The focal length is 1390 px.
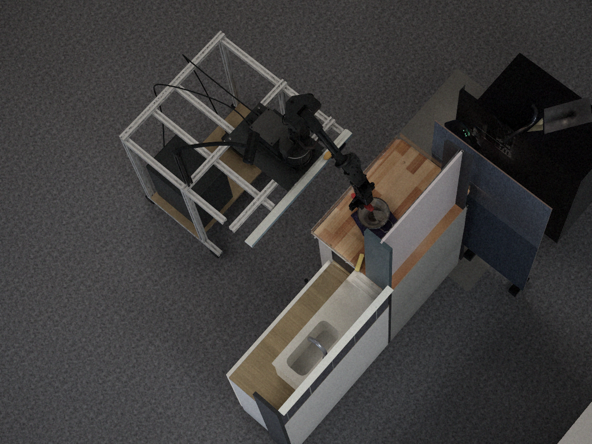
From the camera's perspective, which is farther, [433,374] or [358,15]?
[358,15]

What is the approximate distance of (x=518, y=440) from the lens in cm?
443.9

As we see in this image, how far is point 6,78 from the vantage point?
4.96 metres

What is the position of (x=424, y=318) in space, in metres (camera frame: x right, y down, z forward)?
(0.425, 0.318, 4.587)

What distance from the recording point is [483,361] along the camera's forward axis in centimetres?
452.9

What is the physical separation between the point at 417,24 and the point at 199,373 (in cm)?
146.0

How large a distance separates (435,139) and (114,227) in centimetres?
128.7

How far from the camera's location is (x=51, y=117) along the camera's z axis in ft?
16.08

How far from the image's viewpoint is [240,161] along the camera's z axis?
4.71 m

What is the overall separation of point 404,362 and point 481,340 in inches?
10.35

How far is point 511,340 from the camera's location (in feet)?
14.91

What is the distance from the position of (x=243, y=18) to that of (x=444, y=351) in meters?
1.41

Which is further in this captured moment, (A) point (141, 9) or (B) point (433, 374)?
(A) point (141, 9)

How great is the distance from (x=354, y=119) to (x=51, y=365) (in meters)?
1.33

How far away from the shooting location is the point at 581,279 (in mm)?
4598

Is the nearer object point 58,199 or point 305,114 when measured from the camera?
point 305,114

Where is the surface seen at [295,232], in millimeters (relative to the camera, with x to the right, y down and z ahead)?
(-3, 36, 4709)

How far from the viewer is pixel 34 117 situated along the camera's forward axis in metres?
4.90

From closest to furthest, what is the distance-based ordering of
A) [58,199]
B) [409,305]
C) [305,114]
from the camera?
[305,114], [409,305], [58,199]

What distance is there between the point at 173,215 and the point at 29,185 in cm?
54.6

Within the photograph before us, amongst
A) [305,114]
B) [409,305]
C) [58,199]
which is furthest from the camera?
[58,199]

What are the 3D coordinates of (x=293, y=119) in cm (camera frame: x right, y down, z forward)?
(-0.5, -27.7, 374.9)

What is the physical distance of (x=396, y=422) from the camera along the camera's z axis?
4.48 metres
